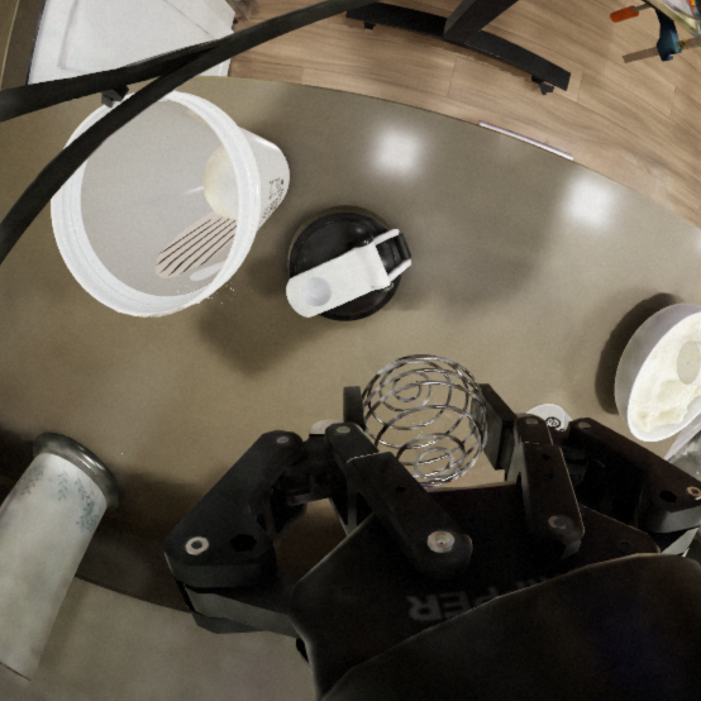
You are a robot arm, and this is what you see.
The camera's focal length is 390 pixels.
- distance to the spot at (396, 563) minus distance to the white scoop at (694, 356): -20.8cm
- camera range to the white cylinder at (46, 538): 31.8cm
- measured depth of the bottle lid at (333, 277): 28.1cm
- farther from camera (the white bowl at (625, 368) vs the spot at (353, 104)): the white bowl at (625, 368)
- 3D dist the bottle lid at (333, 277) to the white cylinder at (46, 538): 43.6cm
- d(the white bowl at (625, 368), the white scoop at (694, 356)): 7.7cm
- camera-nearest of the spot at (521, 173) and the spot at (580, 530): the spot at (580, 530)
